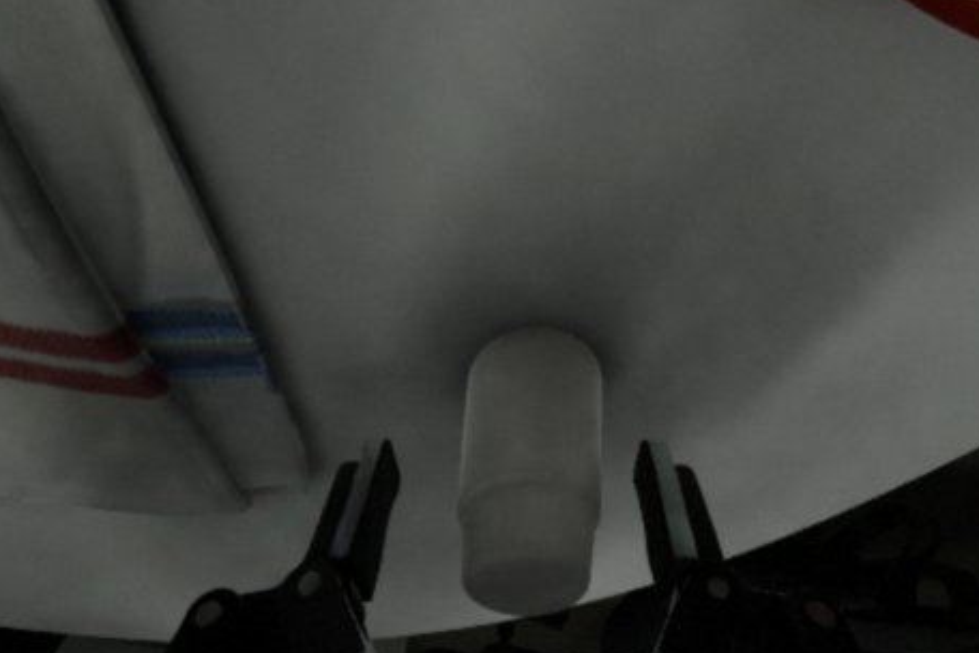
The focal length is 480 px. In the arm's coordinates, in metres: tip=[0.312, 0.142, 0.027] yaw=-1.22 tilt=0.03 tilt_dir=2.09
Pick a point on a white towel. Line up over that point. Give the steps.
White towel: pixel (140, 243)
Where the gripper would land: (520, 392)
Error right in the picture ~ -0.095 m
Error up in the picture ~ 0.056 m
Picture right, in the arm's axes = (cos(yaw), sin(yaw)) = (cos(-1.22), sin(-1.22)) = (0.344, -0.939)
Picture up, in the arm's axes = (-sin(yaw), cos(yaw)) = (0.939, 0.344)
Move = error right * picture right + error up * picture up = -0.095 * (0.344, -0.939) + 0.056 * (0.939, 0.344) = (0.020, 0.108) m
Goal = tip + move = (0.312, 0.142) + (0.020, 0.108) = (0.332, 0.250) m
Length of the move = sqrt(0.020**2 + 0.108**2) = 0.110 m
Lined up already (within 0.02 m)? 0.110 >= 0.02, so no
